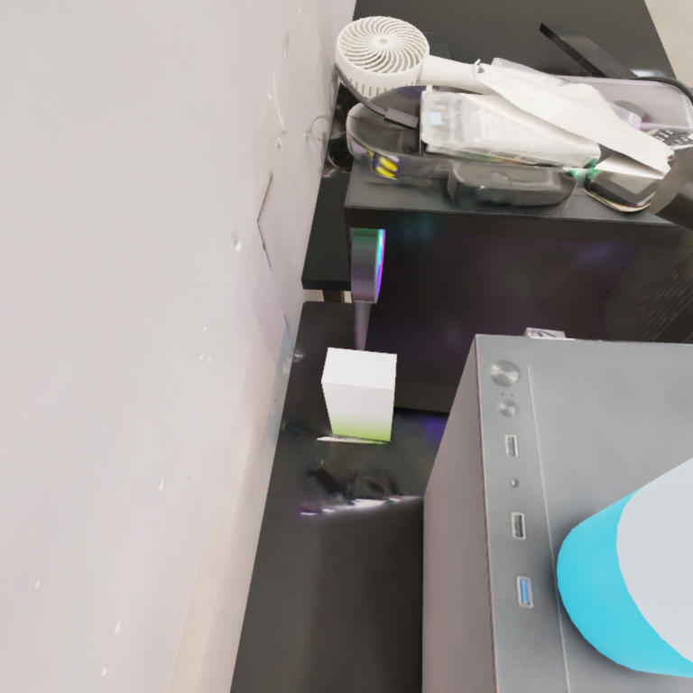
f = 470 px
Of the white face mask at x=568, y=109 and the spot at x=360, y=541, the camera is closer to the white face mask at x=568, y=109.
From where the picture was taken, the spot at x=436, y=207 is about 424 mm away.
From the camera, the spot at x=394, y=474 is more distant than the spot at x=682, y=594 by 594 mm.
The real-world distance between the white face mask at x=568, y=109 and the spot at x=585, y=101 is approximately 27 mm.
